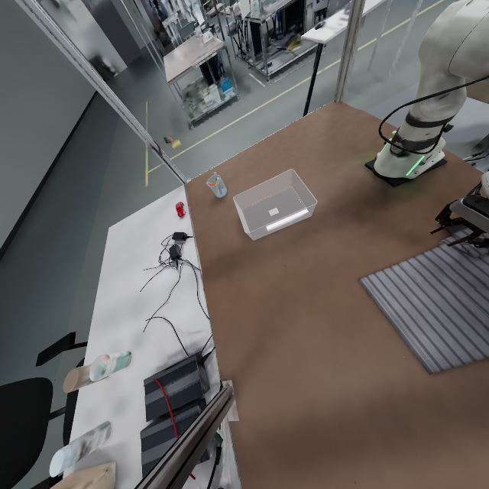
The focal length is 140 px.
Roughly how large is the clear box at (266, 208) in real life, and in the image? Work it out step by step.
Physical size ≈ 33.2 cm
Edge pixels: (240, 221), (308, 189)
Size in the image = √((308 - 240)² + (221 - 189)²) = 75 px
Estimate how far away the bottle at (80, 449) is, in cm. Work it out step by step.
Physical size ≈ 6.9 cm
Edge pixels: (74, 440), (85, 456)
Size in the image = √((85 - 74)² + (456 - 440)²) = 19 px
Distance from the camera = focal length × physical size / size in the image = 140 × 6.9 / 19 = 50.8 cm
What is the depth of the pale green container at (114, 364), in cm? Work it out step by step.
Physical size ≈ 8.2 cm
Edge pixels: (105, 354), (113, 372)
Size in the image = √((113 - 105)² + (372 - 354)²) = 20 px
Distance from the camera = focal length × physical size / size in the image = 140 × 8.2 / 20 = 57.4 cm
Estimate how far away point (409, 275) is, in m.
0.468
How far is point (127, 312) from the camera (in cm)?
76.7
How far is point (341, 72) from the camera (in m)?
0.808
